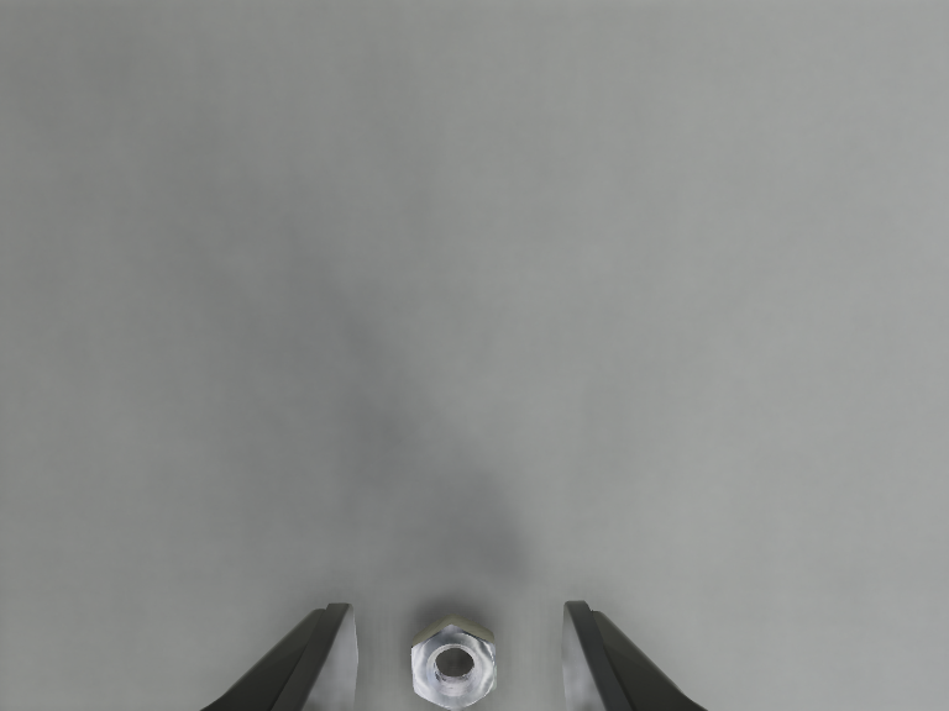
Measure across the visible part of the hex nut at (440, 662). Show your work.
Real size: about 1.3 cm
Edge pixels: (411, 662), (495, 662)
Size in the image = 495 - 411 = 84 px
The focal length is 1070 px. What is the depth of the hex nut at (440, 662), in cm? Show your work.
Distance = focal length * real size / size in the image = 1070 * 1.3 / 84 = 16.6 cm
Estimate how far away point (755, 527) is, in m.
0.161
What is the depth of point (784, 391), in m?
0.157
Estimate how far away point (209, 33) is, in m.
0.150
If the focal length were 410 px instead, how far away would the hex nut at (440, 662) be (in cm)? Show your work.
Distance = focal length * real size / size in the image = 410 * 1.3 / 84 = 6.3 cm
